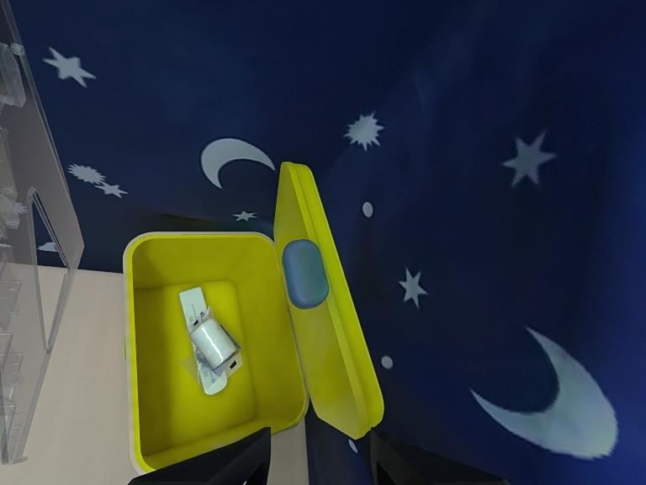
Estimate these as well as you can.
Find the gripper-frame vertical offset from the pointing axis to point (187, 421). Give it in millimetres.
down by 119
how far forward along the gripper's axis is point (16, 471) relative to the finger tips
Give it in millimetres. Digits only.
154
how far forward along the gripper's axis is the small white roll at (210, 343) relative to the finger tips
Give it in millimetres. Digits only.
232
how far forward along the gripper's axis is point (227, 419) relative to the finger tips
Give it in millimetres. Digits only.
252
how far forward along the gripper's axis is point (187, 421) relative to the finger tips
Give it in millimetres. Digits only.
231
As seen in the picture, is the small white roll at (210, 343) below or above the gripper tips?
above
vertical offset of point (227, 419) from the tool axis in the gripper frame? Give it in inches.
down by 5.1
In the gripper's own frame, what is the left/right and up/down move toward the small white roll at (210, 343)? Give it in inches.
left by 5.3, then down by 1.1
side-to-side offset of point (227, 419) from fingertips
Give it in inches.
left by 4.7
